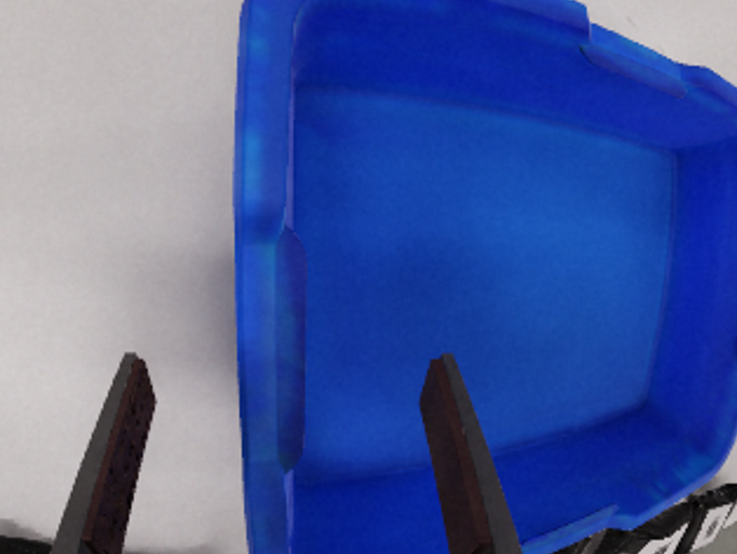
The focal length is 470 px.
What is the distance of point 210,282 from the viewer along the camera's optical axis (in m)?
0.18

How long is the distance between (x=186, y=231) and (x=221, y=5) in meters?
0.10

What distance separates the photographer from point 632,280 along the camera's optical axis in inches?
10.79

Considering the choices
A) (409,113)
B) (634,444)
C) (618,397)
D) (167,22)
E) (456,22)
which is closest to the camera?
(456,22)

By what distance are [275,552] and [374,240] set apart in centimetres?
13.1

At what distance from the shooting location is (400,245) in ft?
0.68

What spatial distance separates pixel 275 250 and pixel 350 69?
0.293ft

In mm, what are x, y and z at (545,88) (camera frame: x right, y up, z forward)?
(81, 83, 187)

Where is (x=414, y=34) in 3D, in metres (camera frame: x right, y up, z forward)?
(0.018, 0.082, 0.143)

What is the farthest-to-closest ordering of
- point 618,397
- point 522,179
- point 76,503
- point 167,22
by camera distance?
point 618,397
point 522,179
point 167,22
point 76,503

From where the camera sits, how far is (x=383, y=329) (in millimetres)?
213

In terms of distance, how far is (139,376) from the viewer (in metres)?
0.11

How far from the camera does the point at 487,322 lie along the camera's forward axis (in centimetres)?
23.4

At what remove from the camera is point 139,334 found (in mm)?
176

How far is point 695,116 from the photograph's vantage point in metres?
0.20

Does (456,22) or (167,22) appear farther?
(167,22)

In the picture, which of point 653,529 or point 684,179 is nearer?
point 684,179

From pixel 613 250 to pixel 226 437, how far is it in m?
0.24

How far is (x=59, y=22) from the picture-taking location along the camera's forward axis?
14.0 cm

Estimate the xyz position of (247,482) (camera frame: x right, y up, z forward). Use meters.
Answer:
(-0.035, -0.062, 0.128)

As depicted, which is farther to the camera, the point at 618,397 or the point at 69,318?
the point at 618,397

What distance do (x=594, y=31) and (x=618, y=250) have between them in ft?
0.50
